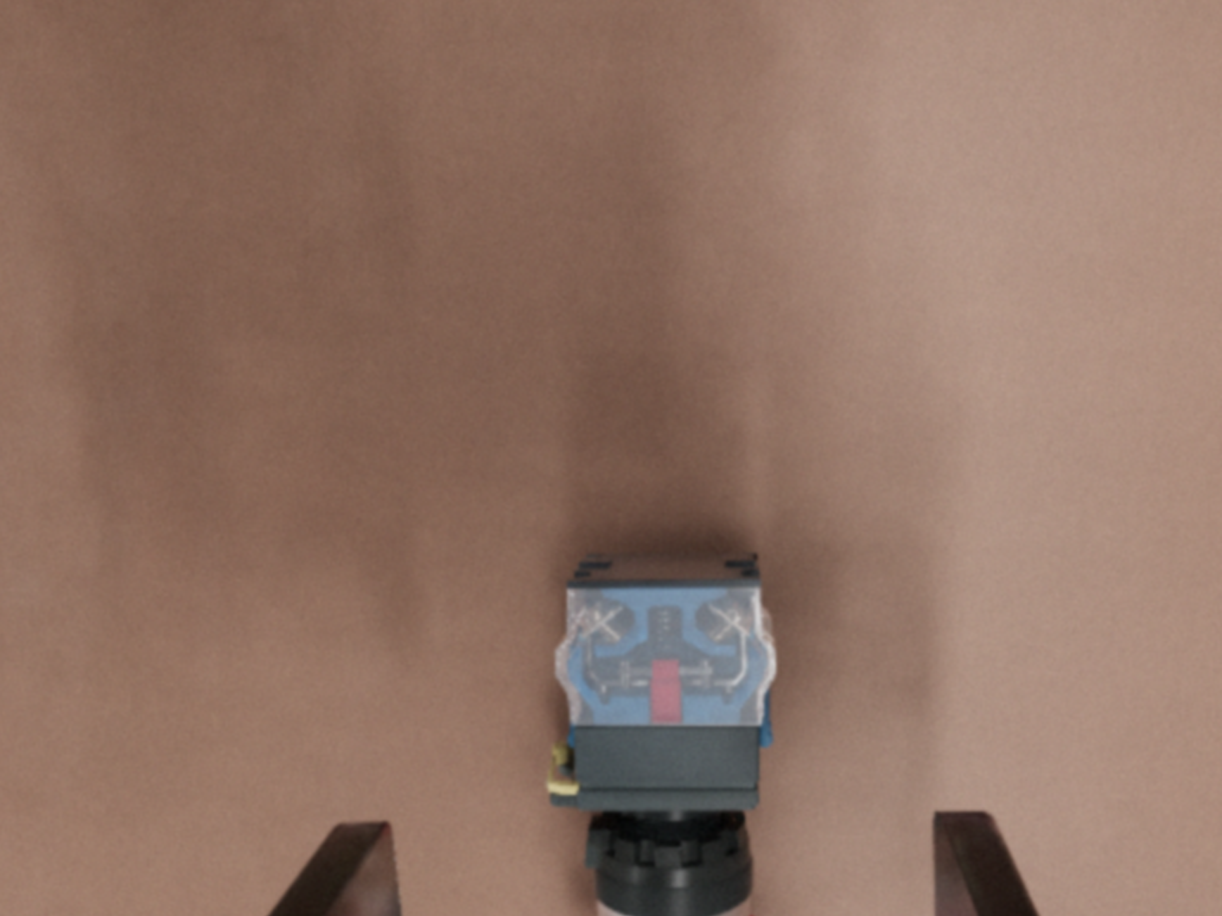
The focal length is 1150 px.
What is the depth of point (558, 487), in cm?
21.5
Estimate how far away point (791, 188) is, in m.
0.202
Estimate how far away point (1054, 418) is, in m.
0.209
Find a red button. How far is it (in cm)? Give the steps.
Location: (663, 860)
Opposite edges: (548, 788), (758, 784)
Span in pixels = √((758 − 548)² + (788 − 784)²) = 210 px
Actual span ≈ 3.6 cm
Depth = focal length × actual span ÷ span in pixels = 1150 × 3.6 ÷ 210 = 19.7 cm
